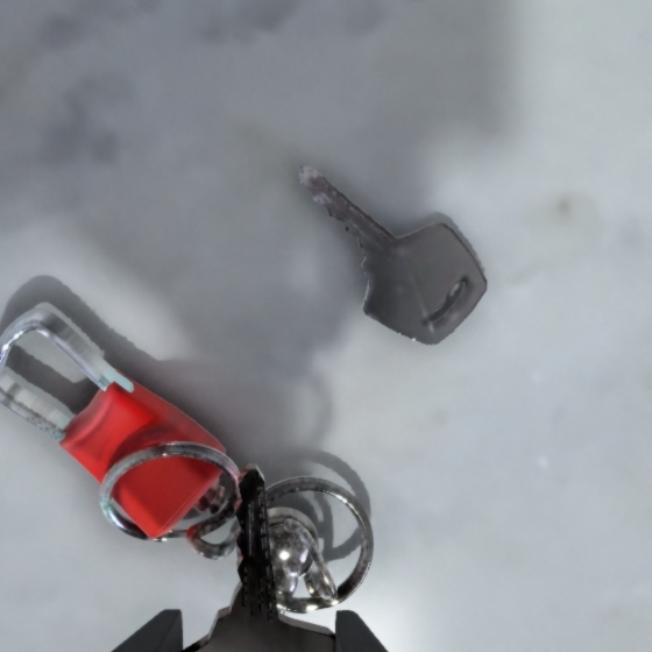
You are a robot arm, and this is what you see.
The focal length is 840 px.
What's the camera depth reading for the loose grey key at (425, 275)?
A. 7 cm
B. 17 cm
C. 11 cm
B
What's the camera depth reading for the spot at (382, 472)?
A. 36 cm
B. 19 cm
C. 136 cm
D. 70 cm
B
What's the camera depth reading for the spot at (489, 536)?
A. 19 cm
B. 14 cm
A
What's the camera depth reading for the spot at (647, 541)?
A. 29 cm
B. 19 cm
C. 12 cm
B
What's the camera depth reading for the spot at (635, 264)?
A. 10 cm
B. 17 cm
B
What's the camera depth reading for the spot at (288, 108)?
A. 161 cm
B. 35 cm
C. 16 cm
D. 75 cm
C
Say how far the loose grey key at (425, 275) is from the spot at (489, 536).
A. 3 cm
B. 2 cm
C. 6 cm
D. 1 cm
C
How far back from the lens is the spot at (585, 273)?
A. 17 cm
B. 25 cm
A
